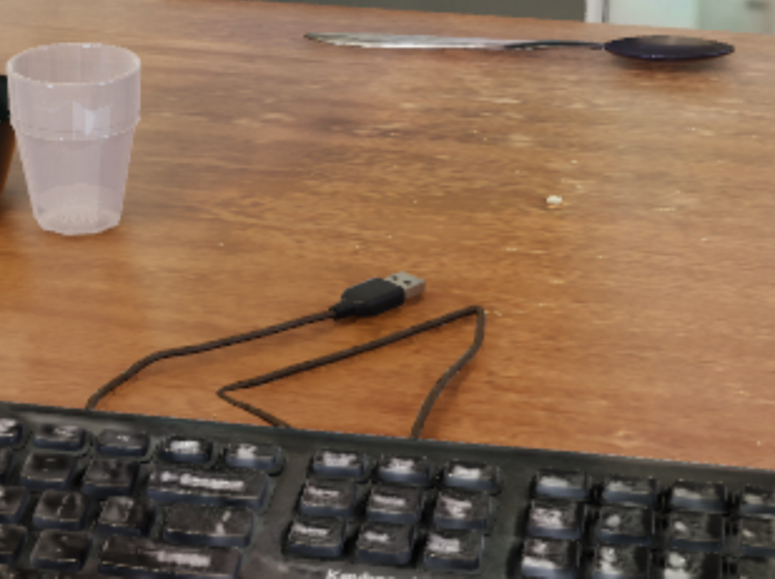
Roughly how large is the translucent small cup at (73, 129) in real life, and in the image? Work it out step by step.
Physical size: about 7.6 cm
Edge pixels: (73, 42), (73, 235)
Size in pixels = 235 - 42 = 193 px
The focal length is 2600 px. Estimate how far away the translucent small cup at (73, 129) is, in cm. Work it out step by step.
Depth = focal length * physical size / size in pixels = 2600 * 7.6 / 193 = 102.4 cm
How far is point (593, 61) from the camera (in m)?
1.174
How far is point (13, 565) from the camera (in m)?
0.719
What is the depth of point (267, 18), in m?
1.243
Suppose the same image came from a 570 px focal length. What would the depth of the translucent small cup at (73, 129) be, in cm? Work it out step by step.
Depth = focal length * physical size / size in pixels = 570 * 7.6 / 193 = 22.4 cm
